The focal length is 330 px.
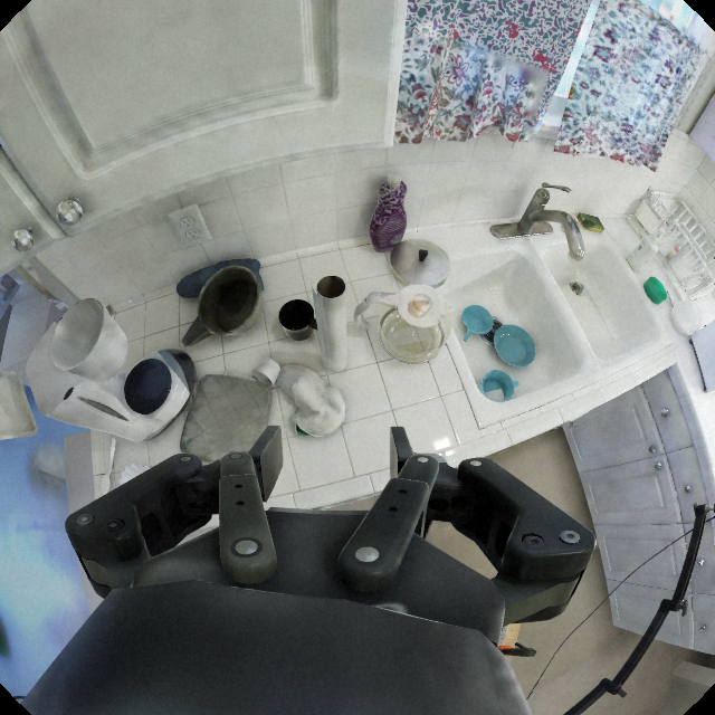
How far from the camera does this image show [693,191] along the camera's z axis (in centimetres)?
80.9

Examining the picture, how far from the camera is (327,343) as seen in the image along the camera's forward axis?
0.59 m

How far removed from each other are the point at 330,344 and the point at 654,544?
5.142ft

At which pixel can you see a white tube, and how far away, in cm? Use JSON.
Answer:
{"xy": [327, 291], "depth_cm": 51.1}

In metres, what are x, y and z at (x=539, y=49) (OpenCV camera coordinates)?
(0.348, -0.590, 0.373)

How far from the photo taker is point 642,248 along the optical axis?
2.650 feet

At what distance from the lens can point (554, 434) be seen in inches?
61.71

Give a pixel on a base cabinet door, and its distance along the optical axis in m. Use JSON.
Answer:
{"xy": [618, 503], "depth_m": 1.098}

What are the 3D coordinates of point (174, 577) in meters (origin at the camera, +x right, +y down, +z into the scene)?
(-0.039, 0.047, 0.053)

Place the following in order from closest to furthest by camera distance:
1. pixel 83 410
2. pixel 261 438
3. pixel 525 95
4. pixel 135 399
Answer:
pixel 261 438 → pixel 83 410 → pixel 525 95 → pixel 135 399

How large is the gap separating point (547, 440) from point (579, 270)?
93.6 cm

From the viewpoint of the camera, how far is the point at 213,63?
0.17 meters

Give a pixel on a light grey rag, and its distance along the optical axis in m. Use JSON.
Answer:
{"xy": [306, 392], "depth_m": 0.652}

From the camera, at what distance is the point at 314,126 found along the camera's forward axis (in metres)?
0.26

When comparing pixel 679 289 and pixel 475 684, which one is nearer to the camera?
pixel 475 684

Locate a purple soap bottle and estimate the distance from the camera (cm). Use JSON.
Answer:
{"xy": [392, 216], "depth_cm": 73.2}

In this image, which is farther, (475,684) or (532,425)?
(532,425)

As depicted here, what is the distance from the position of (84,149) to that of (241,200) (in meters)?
0.48

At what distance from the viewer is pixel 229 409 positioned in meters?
0.66

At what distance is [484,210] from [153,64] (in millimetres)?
918

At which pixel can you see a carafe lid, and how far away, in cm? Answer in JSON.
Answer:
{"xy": [423, 298], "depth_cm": 62.5}

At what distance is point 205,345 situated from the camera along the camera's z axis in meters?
0.74
